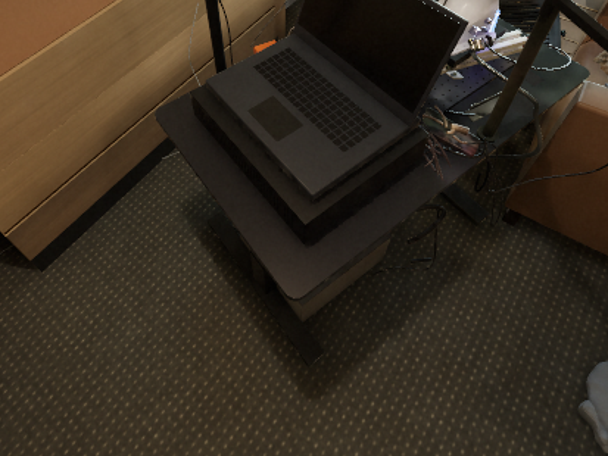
The depth at the laptop near (367, 27) is 1.0 m.
The distance between the lens and the spot at pixel (19, 244) is 1.5 m.
The range from the camera to the spot at pixel (178, 412) is 1.6 m.
The estimated depth of the spot at pixel (293, 162) from the camera is 1.0 m.
In this image, the depth of the spot at pixel (93, 40) is roughly 1.3 m.
The camera is separated from the spot at pixel (109, 180) by 1.7 m.
The z-distance from the camera to the spot at pixel (245, 296) is 1.8 m.
The distance from the camera to the spot at pixel (64, 78) is 1.3 m.
